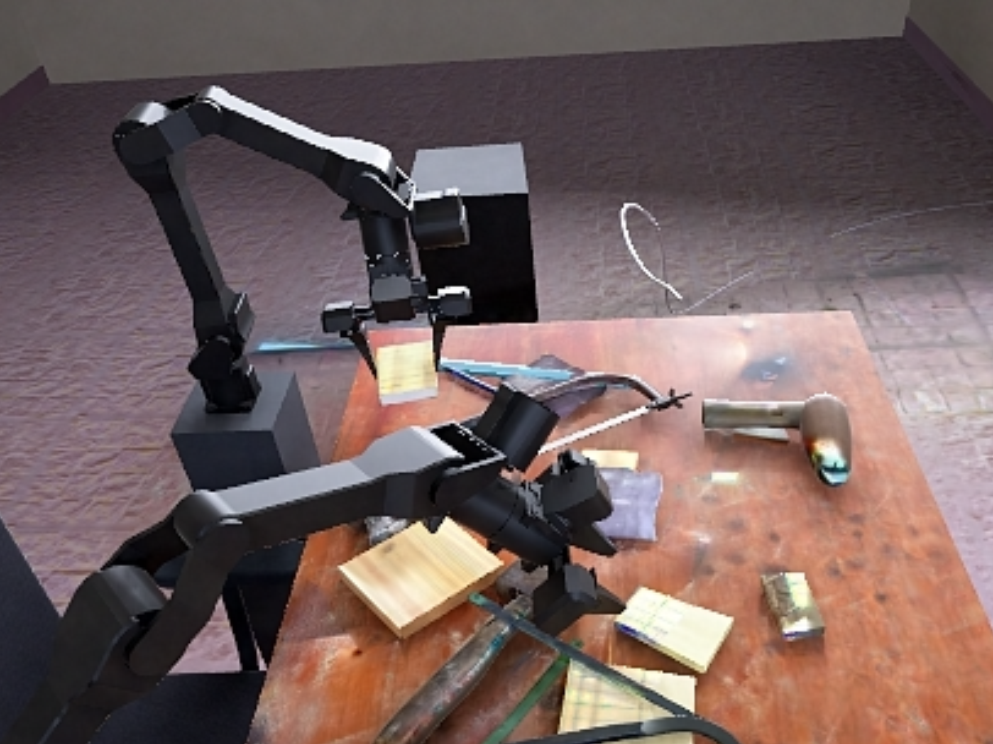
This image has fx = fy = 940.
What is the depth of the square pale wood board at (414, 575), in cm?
102.1
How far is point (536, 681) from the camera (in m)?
0.926
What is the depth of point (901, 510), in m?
1.083
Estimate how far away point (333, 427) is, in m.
2.692
